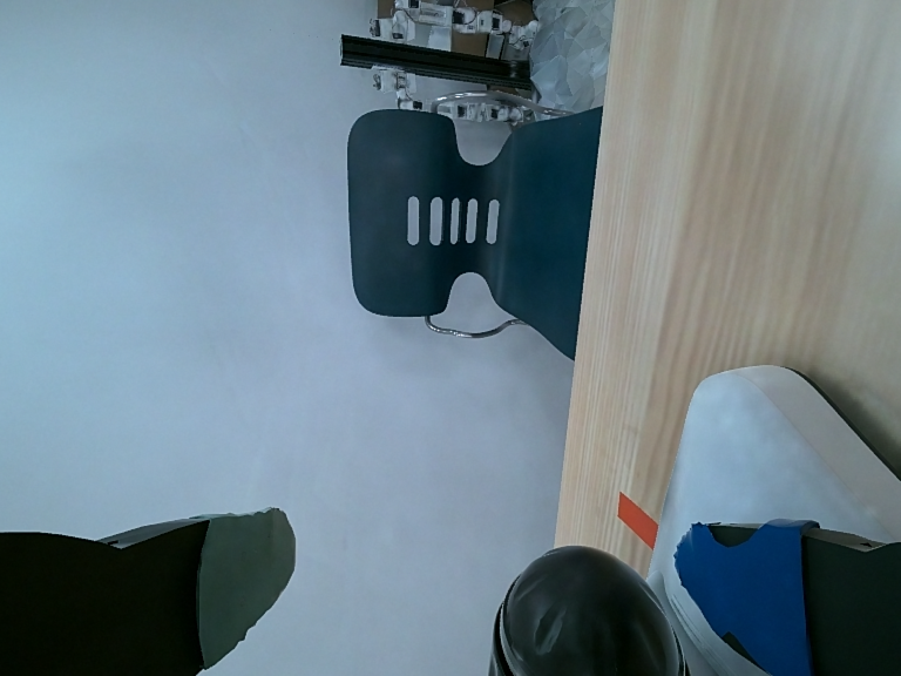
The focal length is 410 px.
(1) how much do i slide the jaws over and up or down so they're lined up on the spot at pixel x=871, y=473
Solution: Right 13.3 cm, up 1.3 cm
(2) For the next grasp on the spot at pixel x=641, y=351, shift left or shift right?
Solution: Right
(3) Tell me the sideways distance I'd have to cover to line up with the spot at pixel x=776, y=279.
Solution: Right 13.6 cm
